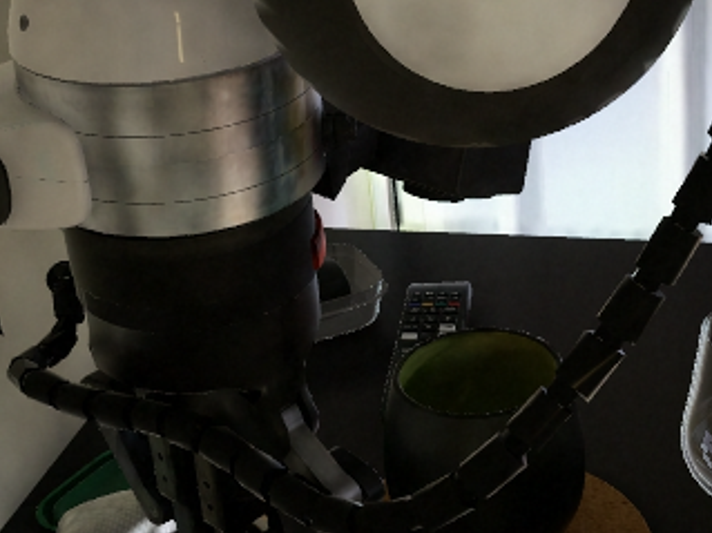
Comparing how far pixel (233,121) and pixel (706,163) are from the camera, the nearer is pixel (706,163).
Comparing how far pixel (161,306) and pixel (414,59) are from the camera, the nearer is pixel (414,59).
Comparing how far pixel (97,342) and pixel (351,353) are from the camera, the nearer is pixel (97,342).
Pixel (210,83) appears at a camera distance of 410 mm.
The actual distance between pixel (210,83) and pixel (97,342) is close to 101 mm.
